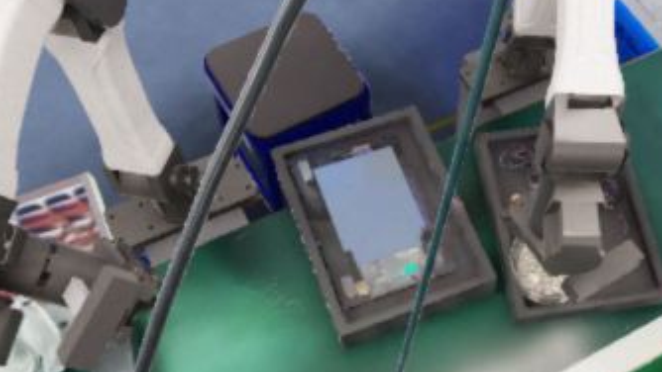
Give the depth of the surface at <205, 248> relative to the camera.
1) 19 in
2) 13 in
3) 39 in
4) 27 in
3

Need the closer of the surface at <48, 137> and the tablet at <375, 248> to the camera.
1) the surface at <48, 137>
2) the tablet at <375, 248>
2

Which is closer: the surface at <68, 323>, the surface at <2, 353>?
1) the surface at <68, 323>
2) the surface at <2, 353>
2

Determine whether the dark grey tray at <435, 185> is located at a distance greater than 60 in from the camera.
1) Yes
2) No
2

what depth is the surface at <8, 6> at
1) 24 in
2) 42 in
1

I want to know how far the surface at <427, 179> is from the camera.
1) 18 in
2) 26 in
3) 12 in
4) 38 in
4

